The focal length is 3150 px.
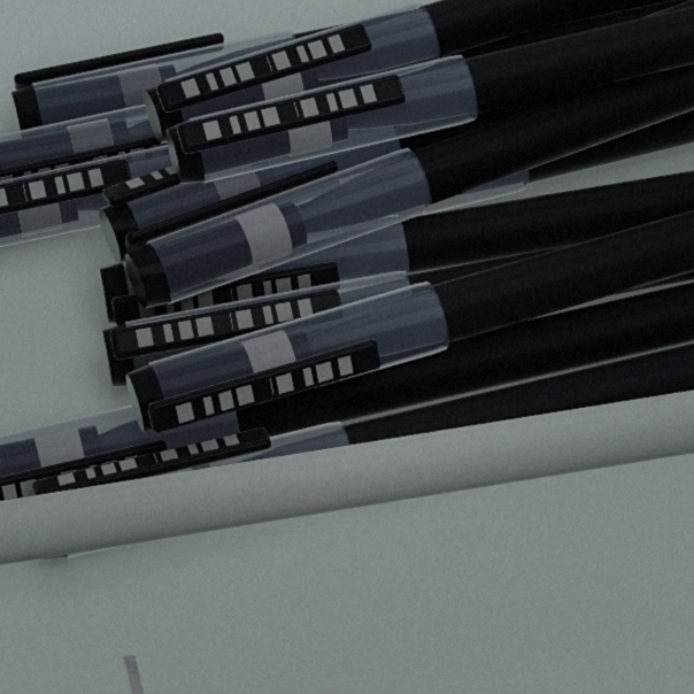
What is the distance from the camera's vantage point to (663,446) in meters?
0.261

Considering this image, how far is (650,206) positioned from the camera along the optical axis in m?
0.531

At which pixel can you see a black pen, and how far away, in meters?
(299, 217), 0.518 meters

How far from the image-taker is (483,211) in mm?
530

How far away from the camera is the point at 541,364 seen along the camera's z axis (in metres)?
0.512

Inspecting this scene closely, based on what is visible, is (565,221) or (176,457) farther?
(565,221)

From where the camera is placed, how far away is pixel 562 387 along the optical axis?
19.86 inches

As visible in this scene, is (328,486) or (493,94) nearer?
(328,486)

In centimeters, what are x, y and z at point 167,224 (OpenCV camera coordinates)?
(-3.0, -2.0, 51.8)

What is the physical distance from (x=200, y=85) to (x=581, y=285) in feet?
0.251

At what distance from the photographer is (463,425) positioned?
1.644ft

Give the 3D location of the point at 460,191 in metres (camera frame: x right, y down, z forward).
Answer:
(0.019, -0.026, 0.528)

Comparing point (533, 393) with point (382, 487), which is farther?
point (533, 393)

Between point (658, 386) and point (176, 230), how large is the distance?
83 mm

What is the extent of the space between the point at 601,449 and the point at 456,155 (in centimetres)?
26.9

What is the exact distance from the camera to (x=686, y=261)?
1.682 feet

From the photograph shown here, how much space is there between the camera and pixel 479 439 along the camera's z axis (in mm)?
260
